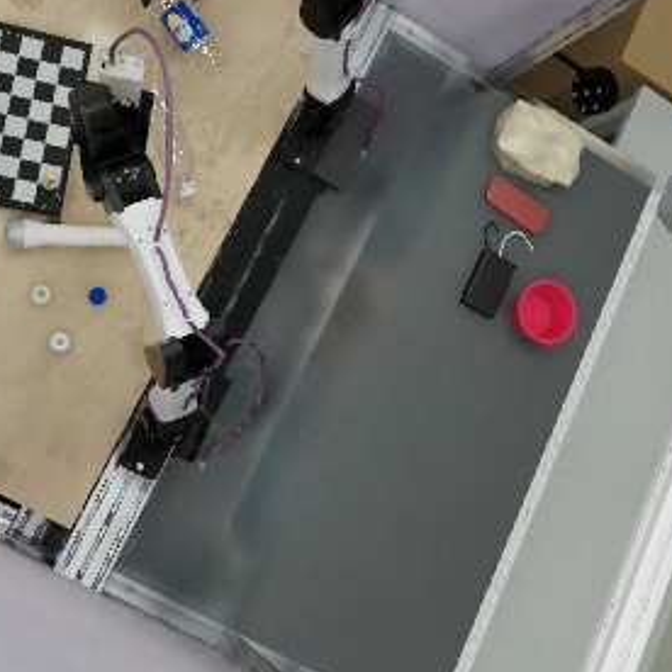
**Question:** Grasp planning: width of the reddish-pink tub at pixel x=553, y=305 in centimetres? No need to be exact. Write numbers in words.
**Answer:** Thirteen centimetres

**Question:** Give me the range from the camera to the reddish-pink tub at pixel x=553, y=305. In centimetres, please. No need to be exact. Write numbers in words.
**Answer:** One hundred ninety-one centimetres

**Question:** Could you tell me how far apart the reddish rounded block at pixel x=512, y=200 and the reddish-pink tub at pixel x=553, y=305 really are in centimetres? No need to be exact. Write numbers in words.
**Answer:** Twenty-two centimetres

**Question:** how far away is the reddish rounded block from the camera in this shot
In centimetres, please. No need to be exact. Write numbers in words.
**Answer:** One hundred ninety-two centimetres

